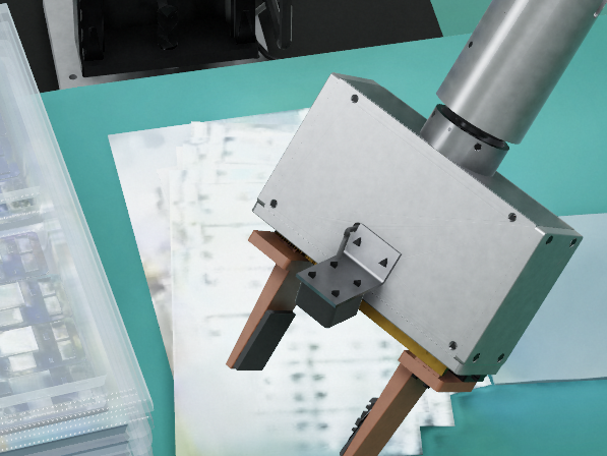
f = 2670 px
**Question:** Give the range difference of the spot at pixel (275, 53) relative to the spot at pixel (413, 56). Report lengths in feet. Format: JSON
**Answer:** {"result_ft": 1.5}

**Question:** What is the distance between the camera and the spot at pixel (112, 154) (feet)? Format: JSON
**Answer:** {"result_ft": 5.4}

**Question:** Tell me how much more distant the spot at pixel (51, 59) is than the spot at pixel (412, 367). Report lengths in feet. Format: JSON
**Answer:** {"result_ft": 2.9}

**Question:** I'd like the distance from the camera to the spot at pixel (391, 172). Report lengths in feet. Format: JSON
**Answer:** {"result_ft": 4.3}

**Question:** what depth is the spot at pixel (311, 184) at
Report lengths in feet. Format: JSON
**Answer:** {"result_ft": 4.3}

